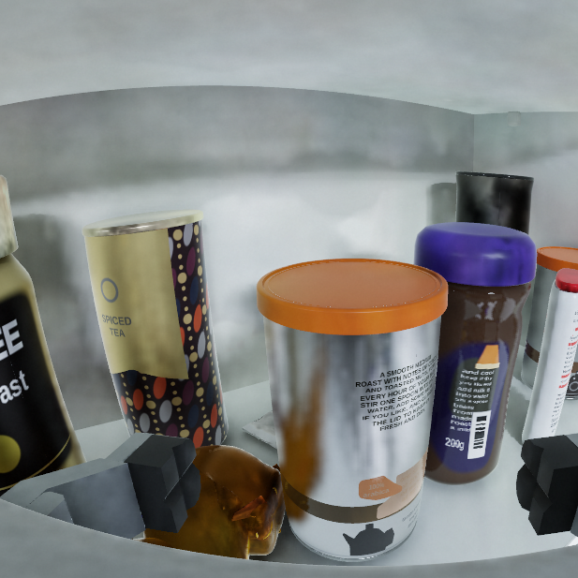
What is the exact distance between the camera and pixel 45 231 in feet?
0.803

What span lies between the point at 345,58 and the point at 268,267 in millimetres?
171

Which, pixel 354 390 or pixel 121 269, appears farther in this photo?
pixel 121 269

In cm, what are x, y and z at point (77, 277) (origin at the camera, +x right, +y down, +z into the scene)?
(-14.9, -0.9, 26.2)

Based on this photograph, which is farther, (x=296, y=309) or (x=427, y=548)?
(x=427, y=548)

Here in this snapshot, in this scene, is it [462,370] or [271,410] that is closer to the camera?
[462,370]

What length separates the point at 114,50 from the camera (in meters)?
0.162

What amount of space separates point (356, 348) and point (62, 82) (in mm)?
224

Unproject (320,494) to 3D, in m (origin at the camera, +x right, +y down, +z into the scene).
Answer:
(0.011, 0.085, 0.155)

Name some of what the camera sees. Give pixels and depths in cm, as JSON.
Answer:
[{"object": "white container", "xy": [570, 313], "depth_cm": 18.9}, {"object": "patterned tea tin", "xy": [146, 322], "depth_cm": 21.6}, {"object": "orange lid", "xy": [360, 284], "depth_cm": 15.5}, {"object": "silver can", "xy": [323, 395], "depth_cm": 13.9}]

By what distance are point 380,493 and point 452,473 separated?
77mm

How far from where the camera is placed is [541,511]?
6.3 centimetres

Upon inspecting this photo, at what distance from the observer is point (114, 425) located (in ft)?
0.948

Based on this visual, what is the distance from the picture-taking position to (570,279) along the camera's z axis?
19.6cm

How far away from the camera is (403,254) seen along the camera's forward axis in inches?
15.08

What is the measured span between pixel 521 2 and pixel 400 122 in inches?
9.77

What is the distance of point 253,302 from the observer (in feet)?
1.072

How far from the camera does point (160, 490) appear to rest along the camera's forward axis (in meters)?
0.076
